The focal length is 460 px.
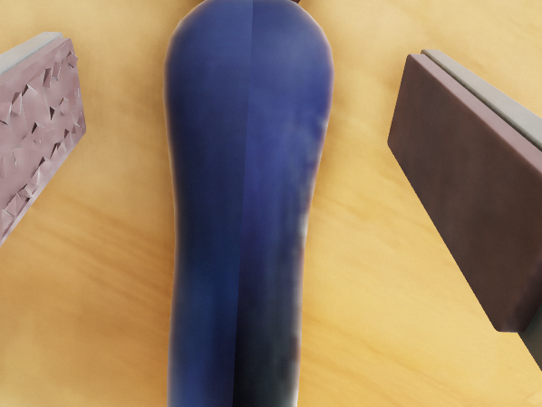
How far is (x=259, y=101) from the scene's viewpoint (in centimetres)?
7.7

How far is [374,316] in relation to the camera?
0.13 m

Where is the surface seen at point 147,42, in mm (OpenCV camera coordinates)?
(-28, -36, 103)

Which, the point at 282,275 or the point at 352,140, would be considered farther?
the point at 352,140

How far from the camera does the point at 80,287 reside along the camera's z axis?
0.411 feet

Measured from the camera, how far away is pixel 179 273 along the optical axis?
3.64 inches

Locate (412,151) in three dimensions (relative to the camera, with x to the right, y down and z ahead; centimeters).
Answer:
(2.6, -0.9, 8.5)

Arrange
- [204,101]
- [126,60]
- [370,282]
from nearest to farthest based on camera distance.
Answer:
1. [204,101]
2. [126,60]
3. [370,282]

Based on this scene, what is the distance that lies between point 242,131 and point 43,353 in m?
0.10

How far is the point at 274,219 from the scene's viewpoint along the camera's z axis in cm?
8.6

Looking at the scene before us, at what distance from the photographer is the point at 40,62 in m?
0.07

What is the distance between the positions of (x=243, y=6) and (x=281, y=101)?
0.68 inches

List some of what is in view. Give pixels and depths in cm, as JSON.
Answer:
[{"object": "chisel", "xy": [281, 95], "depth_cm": 7.8}]

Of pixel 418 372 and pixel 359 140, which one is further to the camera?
pixel 418 372

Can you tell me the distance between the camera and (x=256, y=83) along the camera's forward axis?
0.08 metres

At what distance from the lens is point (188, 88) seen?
0.08 meters
